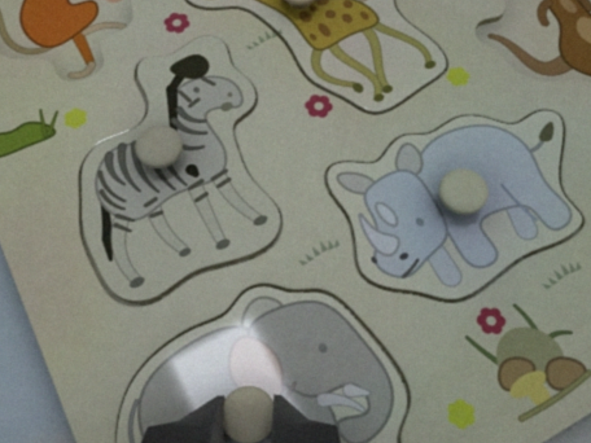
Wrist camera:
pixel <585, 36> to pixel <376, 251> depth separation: 0.03 meters
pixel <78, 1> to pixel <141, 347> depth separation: 0.05 meters
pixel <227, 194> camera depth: 0.19 meters
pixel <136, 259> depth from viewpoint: 0.19 meters
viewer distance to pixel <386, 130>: 0.20 meters
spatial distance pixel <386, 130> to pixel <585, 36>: 0.07 meters
